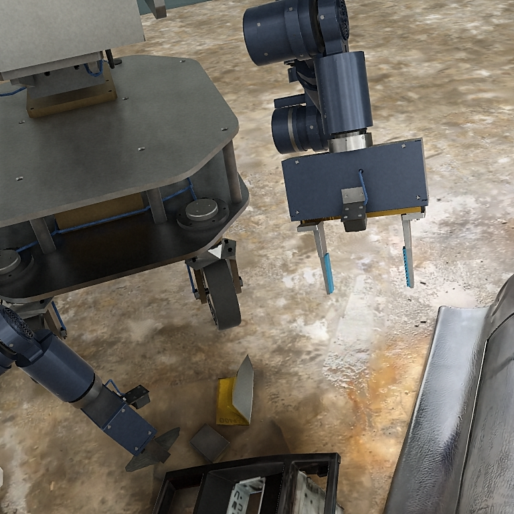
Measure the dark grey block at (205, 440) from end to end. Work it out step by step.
Physical span ≈ 6.3 cm
Edges: (196, 432), (223, 456)
Span in pixels = √((223 - 196)² + (456 - 432)²) = 36 px
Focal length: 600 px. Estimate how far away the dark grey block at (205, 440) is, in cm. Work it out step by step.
Depth = focal length × physical span / span in pixels = 600 × 6.3 / 36 = 105.0 cm
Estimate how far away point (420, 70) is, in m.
2.104
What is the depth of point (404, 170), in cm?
66.2
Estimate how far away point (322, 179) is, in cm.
69.3
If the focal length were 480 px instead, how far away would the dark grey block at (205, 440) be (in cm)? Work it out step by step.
Depth = focal length × physical span / span in pixels = 480 × 6.3 / 36 = 84.0 cm
